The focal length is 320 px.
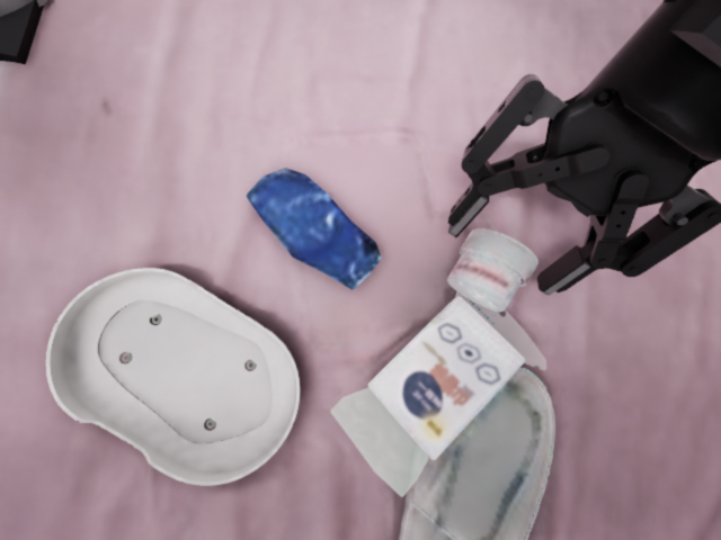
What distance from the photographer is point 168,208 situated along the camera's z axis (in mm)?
249

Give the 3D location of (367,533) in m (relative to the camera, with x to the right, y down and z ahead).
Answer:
(0.005, 0.195, 0.239)

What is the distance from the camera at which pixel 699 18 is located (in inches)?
4.11

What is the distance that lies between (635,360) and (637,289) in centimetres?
6.6

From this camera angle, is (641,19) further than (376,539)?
Yes

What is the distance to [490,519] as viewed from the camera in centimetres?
24.6

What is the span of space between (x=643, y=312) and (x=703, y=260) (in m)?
0.093

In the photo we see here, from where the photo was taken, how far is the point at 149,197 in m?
0.248

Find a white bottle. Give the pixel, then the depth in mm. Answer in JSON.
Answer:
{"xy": [469, 278], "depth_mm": 235}

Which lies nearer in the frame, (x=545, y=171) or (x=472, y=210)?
(x=545, y=171)

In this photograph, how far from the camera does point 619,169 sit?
183mm

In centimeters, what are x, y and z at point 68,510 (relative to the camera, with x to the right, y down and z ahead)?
(-19.2, 15.8, 21.2)

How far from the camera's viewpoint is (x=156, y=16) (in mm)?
271

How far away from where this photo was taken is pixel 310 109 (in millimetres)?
280

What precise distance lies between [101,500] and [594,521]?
373 millimetres

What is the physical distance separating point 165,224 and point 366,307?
168 millimetres

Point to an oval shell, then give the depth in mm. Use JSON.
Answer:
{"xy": [110, 393], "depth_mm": 222}

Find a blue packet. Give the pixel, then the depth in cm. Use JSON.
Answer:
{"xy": [314, 214], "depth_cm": 24.6}

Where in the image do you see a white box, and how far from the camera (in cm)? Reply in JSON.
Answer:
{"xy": [410, 420], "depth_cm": 23.8}

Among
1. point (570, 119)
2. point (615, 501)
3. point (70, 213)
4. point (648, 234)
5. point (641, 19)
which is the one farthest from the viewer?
point (641, 19)

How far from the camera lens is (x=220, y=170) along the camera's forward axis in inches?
10.25
